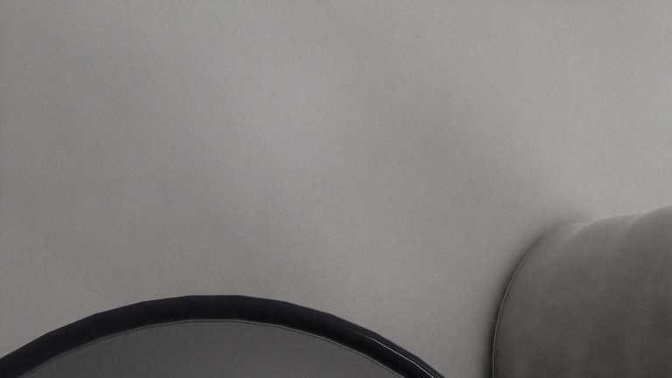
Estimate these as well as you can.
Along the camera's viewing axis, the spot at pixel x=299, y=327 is 0.080m out.
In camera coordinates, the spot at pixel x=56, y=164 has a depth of 0.230m.
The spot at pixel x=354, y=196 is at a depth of 0.291m.
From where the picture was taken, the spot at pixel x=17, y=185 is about 0.223m away.
